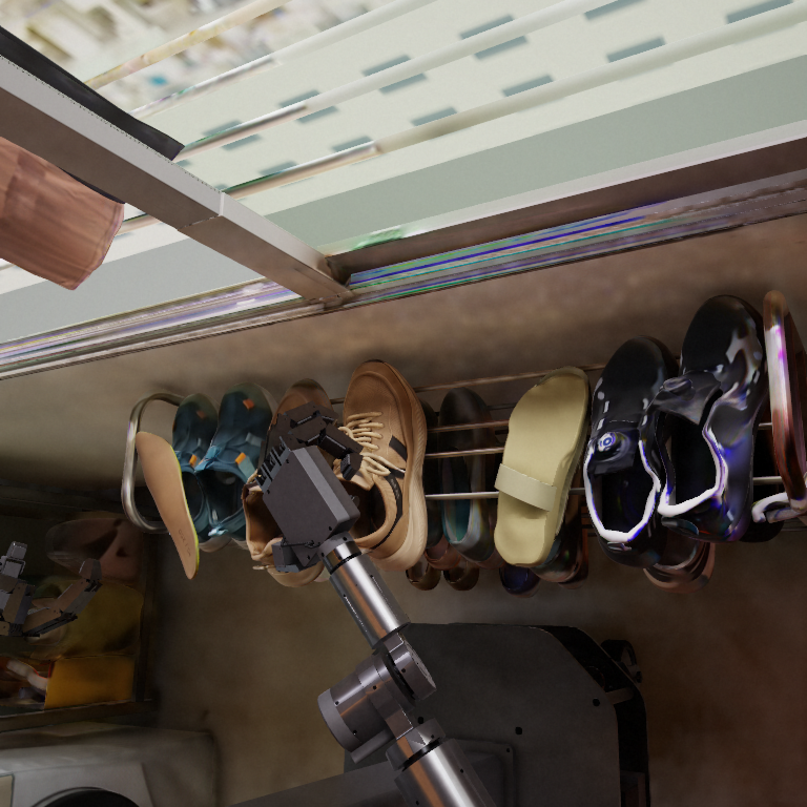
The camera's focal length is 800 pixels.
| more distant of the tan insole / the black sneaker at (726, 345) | the tan insole |
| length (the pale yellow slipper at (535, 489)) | 24.0 cm |
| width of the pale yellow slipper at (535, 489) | 8.3 cm |
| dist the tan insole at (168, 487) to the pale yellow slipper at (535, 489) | 56.1 cm |
